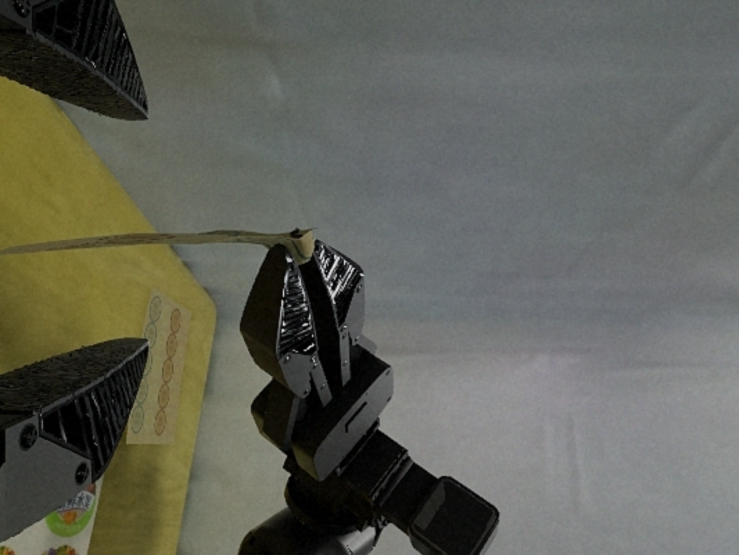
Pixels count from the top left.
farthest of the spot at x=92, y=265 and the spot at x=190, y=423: spot at x=190, y=423
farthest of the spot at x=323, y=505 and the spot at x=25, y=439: spot at x=323, y=505
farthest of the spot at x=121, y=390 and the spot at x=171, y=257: spot at x=171, y=257
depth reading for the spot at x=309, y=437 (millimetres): 327
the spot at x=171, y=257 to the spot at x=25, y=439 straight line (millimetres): 539
